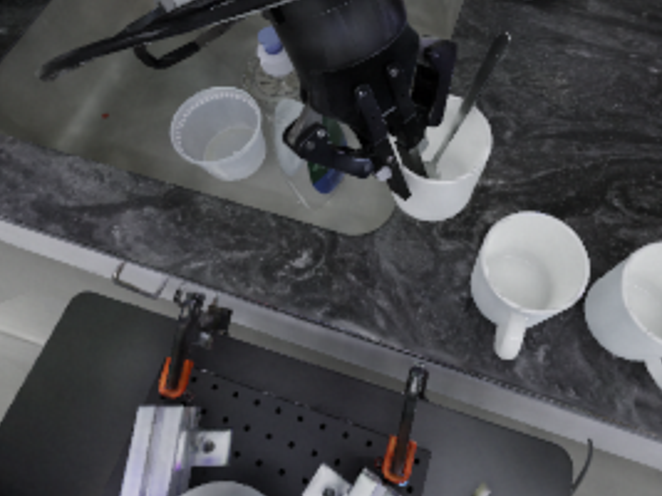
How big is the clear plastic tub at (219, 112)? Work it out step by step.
Physical span ≈ 12.5 cm
Edges: (218, 86), (218, 178)
Span in pixels = 178 − 86 = 92 px
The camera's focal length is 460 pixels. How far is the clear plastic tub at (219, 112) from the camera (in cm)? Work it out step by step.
Depth = focal length × physical span / span in pixels = 460 × 12.5 / 92 = 62.5 cm
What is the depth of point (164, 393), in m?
0.494
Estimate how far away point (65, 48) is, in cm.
65.2
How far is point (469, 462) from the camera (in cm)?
46.9
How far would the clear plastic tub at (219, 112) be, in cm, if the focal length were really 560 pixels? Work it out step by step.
Depth = focal length × physical span / span in pixels = 560 × 12.5 / 92 = 76.1 cm
